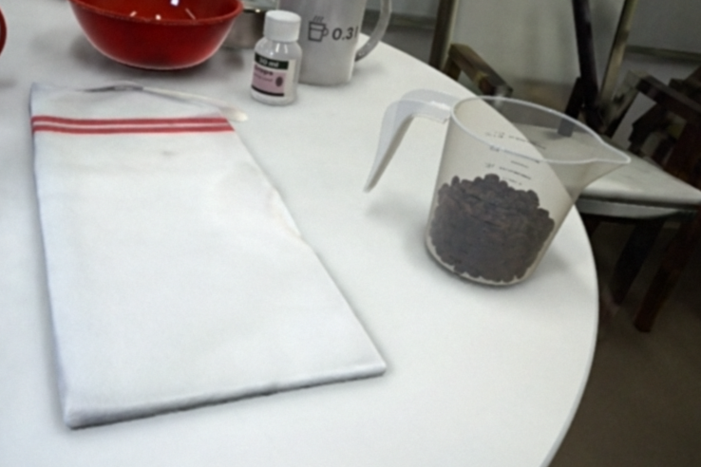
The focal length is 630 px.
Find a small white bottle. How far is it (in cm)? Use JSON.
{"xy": [284, 75], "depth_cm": 52.8}
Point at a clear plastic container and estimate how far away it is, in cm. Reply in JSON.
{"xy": [523, 191], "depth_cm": 31.9}
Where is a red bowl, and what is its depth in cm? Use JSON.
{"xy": [207, 6], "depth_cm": 62.8}
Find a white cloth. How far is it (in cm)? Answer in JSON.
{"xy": [217, 271], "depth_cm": 33.0}
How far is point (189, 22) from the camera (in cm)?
51.7
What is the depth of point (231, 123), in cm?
50.0
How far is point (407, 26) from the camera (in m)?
1.595
